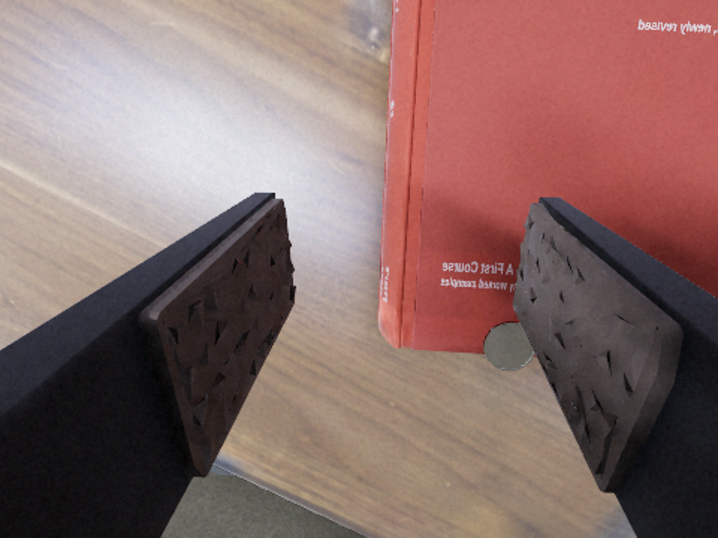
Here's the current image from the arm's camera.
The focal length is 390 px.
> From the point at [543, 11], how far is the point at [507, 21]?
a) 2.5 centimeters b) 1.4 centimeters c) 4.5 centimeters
b
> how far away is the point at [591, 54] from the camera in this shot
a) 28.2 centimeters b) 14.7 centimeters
b
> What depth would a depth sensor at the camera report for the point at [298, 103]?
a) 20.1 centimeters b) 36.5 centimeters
a
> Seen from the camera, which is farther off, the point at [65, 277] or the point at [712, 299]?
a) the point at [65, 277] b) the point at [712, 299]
a
